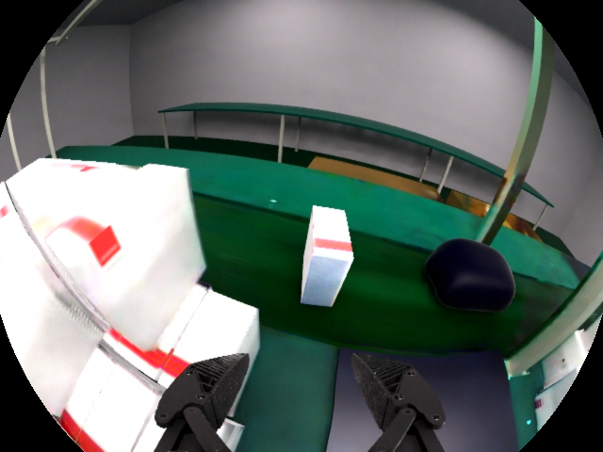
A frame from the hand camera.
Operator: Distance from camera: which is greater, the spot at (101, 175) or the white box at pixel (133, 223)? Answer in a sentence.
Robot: My answer is the spot at (101, 175).
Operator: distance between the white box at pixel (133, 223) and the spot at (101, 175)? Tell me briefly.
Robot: Somewhere around 118 mm.
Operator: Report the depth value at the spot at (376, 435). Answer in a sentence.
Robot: That's 184 mm.
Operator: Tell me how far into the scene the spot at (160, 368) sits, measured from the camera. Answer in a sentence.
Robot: It's about 143 mm away.
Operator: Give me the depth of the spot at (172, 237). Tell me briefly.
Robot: 176 mm from the camera.
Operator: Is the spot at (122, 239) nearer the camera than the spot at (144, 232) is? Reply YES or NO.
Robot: YES
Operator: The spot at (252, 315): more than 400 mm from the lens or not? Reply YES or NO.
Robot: NO
